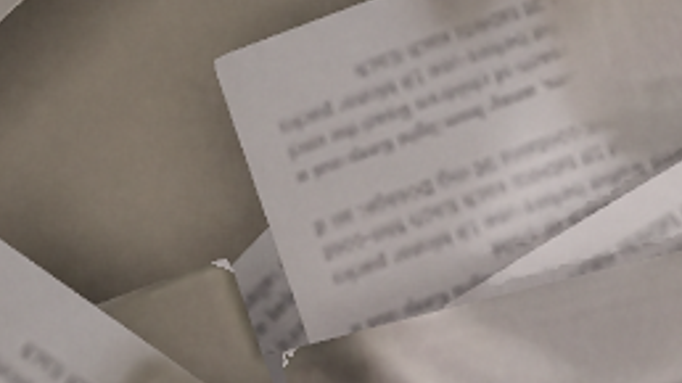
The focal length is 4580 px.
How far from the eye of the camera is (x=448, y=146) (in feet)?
1.37

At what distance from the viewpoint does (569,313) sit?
15.57 inches

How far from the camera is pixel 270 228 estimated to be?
41.9 cm

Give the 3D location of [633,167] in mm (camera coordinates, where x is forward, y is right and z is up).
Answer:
(414, 26, 2)

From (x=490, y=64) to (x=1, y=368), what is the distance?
0.174ft

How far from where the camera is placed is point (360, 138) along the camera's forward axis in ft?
1.38

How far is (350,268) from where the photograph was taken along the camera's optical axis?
41.5cm

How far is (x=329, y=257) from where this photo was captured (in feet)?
1.36

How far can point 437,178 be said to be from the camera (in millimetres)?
417

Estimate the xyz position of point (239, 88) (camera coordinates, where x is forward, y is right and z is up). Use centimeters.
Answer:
(42.4, -0.9, 1.0)

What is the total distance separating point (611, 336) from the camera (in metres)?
0.39

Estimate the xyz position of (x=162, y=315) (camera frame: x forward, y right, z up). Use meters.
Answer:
(0.414, -0.016, -0.011)

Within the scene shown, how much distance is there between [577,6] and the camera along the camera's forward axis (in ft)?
1.38
